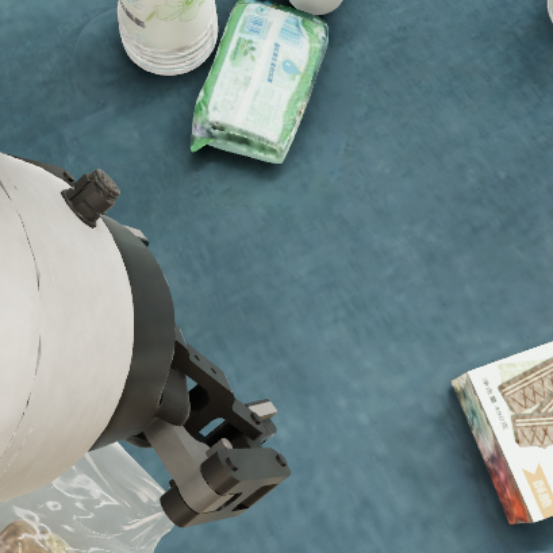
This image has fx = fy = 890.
Q: Next, the distance between the spot at (403, 231) and the green wet wipes pack at (265, 100).
A: approximately 13.7 cm
Q: Estimate depth: the green wet wipes pack at (265, 100).
A: approximately 63.5 cm
Q: At what distance from the camera does the spot at (546, 217) appear?
A: approximately 65.7 cm
Q: What's the range from the camera to the spot at (403, 231)?
A: approximately 64.9 cm
Q: Can you estimate how far the spot at (146, 418) is from the spot at (348, 70)?
A: approximately 47.5 cm
Q: What's the camera's distance to the spot at (463, 431)?
A: approximately 61.0 cm
Q: What is the depth value of the spot at (429, 104)?
A: approximately 67.8 cm
